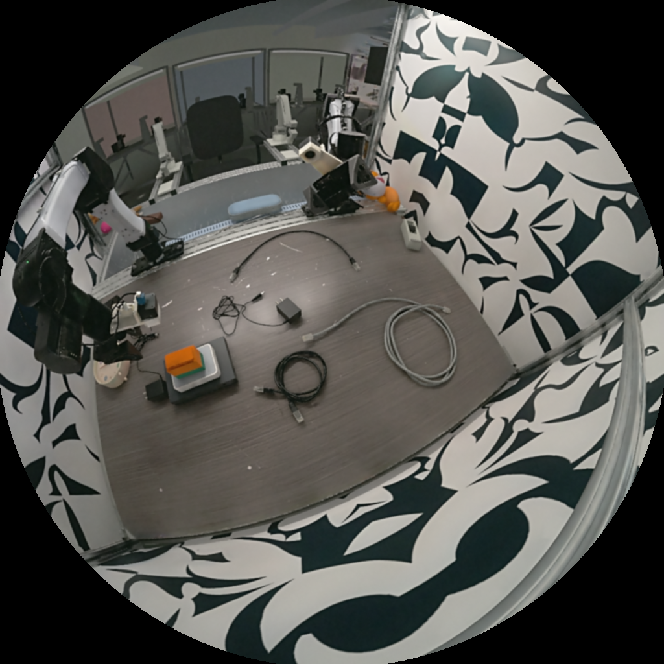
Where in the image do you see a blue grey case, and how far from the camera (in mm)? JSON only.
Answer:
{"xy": [254, 209], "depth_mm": 655}

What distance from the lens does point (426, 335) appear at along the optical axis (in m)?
0.540

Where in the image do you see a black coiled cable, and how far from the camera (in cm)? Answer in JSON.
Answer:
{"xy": [288, 395], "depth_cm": 43.3}

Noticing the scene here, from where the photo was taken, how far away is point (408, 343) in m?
0.524

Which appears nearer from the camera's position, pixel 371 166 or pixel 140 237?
pixel 140 237

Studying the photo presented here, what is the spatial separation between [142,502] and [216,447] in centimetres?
25.4

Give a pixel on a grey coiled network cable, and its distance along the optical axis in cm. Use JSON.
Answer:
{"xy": [307, 338], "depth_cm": 48.7}

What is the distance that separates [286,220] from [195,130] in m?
1.617

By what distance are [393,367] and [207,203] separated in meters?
0.882

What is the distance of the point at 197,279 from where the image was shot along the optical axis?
0.554m

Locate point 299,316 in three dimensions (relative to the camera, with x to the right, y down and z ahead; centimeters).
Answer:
(-7.3, -3.6, 52.4)

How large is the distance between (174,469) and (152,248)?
0.585m

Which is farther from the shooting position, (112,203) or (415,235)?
(415,235)

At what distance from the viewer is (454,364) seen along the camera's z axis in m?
0.505

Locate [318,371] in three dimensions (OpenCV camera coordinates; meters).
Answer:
(-0.026, 0.079, 0.456)

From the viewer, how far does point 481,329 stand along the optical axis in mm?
568

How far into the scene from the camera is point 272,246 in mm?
629

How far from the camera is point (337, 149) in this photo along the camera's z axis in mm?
395

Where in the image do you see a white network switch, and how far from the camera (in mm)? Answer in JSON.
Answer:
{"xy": [214, 373], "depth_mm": 399}

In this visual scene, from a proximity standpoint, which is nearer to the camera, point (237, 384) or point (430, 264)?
point (237, 384)

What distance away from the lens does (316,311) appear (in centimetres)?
54.1
